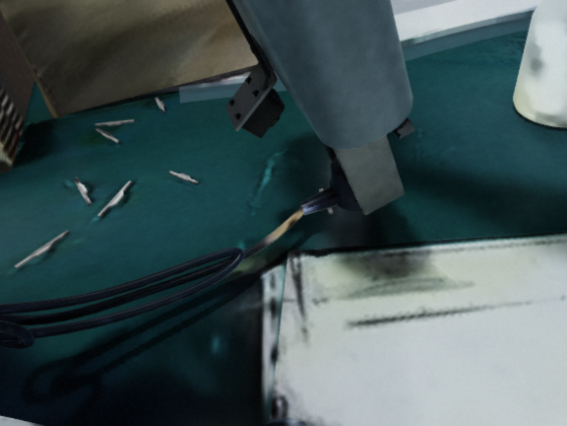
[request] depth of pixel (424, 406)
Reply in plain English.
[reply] The camera sees pixel (424, 406) at a depth of 23.8 cm.
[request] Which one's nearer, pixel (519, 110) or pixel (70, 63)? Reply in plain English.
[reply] Of pixel (519, 110) and pixel (70, 63), the one in front from the camera's view is pixel (519, 110).
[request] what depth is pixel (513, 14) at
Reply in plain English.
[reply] Pixel (513, 14) is at a depth of 51.8 cm.
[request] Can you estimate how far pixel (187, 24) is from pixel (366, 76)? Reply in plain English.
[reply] A string stretched from pixel (366, 76) to pixel (187, 24) would measure 36.6 cm.
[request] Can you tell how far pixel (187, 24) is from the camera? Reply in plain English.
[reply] The scene depth at pixel (187, 24) is 47.6 cm.
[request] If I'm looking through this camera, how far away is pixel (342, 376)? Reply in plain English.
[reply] From the viewpoint of this photo, pixel (342, 376) is 25.5 cm away.
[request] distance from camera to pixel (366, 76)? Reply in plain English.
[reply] Measured from the camera, pixel (366, 76) is 17.1 cm away.
